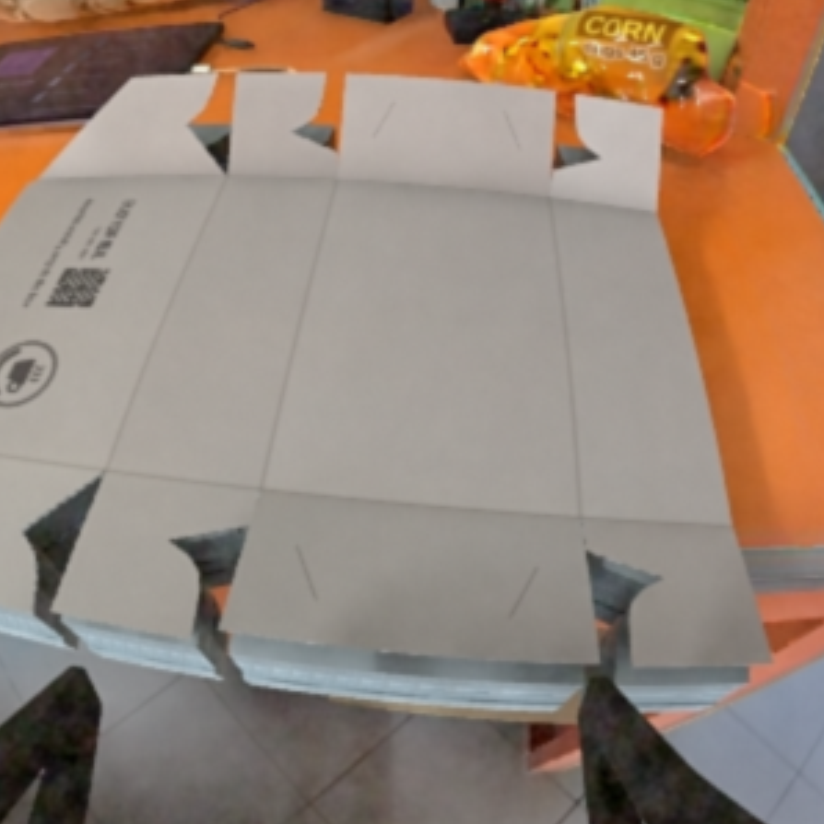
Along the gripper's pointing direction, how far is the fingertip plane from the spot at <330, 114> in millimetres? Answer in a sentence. The remaining forward travel before the fingers are even with the spot at <330, 114> is 395 millimetres.
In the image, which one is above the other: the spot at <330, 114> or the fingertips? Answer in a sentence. The spot at <330, 114> appears above the fingertips in the image.
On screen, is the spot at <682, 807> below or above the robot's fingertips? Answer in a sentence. The spot at <682, 807> appears below the robot's fingertips in the photo.
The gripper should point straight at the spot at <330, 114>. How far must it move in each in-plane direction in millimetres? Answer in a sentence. Relative to where the gripper currently aims, the spot at <330, 114> lies 26 millimetres left and 72 millimetres up.
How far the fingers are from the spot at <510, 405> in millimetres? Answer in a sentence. The spot at <510, 405> sits 139 millimetres from the gripper's fingertips.
